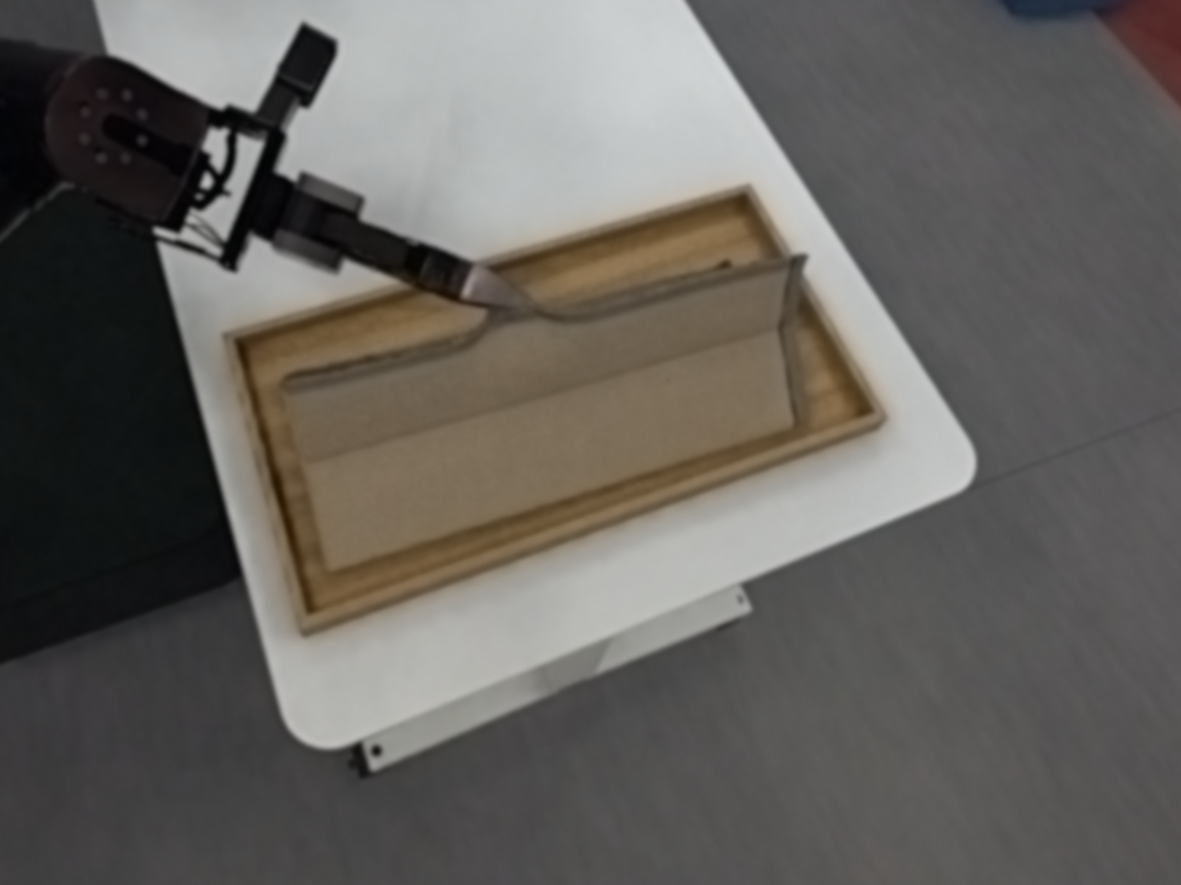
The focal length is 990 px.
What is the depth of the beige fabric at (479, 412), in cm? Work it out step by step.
Physical span ≈ 41.0 cm
Edges: (302, 467), (796, 314)
Span in pixels = √((796 - 302)² + (467 - 314)²) = 517 px
Distance from the camera = focal length · physical span / span in pixels = 990 · 41.0 / 517 = 78.5 cm
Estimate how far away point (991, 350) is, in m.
1.840
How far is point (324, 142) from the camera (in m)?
0.963
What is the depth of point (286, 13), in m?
1.044
